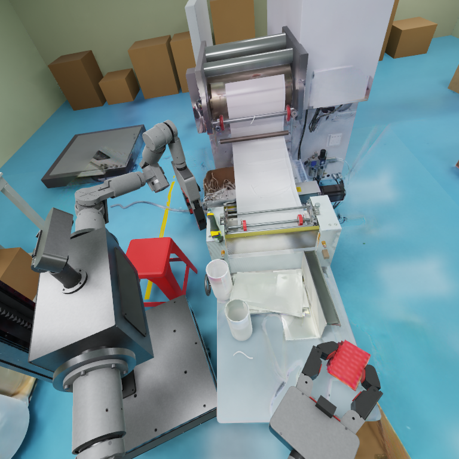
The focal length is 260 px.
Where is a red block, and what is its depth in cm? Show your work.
Position in the image: (345, 368)
Edges: (339, 380), (356, 346)
Apparent size = √((356 - 339)² + (380 - 346)²) = 38 px
True size ≈ 11.1 cm
Distance from the camera = focal length · true size / apparent size = 260 · 11.1 / 38 = 75.9 cm
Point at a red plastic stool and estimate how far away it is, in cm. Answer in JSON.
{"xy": [159, 271], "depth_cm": 137.7}
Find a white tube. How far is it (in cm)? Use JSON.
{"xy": [220, 274], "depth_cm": 109.2}
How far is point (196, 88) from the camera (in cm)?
122.7
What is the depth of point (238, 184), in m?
1.302
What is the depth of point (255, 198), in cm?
121.7
